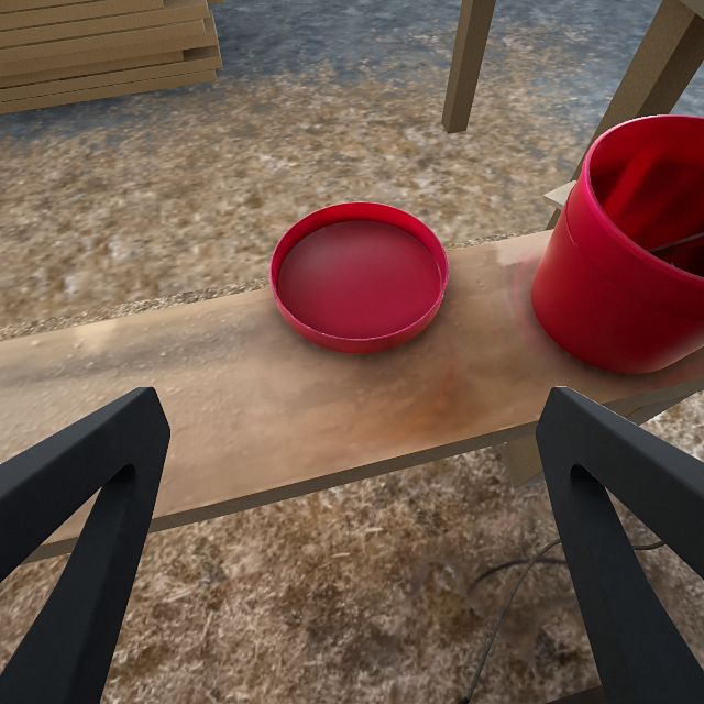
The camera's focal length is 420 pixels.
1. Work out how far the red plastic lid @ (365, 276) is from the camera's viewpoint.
29.7 cm.
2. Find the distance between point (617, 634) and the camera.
6.5 cm.
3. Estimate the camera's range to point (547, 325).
26.6 cm.
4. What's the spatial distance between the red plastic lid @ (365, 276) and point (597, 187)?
15.3 cm.
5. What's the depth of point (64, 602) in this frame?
6.7 cm.
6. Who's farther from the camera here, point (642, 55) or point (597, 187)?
Point (642, 55).
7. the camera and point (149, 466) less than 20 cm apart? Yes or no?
Yes.
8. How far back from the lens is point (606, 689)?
6.8 cm.
